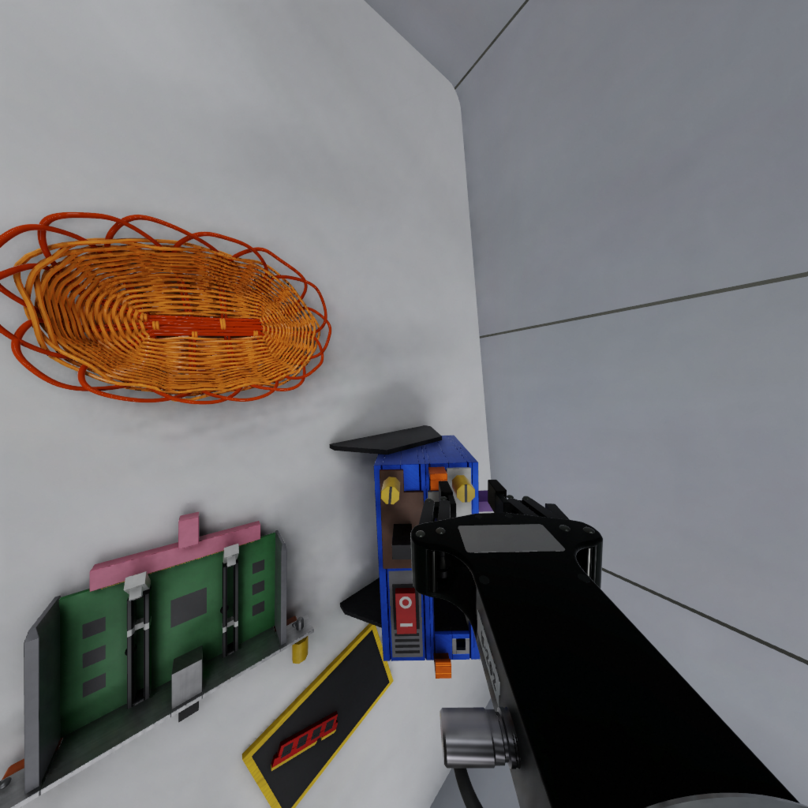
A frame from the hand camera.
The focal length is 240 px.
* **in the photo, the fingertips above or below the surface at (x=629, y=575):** above
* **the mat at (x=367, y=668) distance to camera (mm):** 316
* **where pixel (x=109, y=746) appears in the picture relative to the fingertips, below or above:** below
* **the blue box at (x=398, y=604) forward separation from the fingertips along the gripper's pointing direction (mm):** 19
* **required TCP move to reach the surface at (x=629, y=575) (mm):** right 290, down 208 and forward 166
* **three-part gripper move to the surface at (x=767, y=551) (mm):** right 346, down 100 and forward 74
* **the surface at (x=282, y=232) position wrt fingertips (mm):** left 169, up 231 and forward 69
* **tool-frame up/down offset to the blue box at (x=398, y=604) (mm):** down 114
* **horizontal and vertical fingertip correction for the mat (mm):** left 100 and down 293
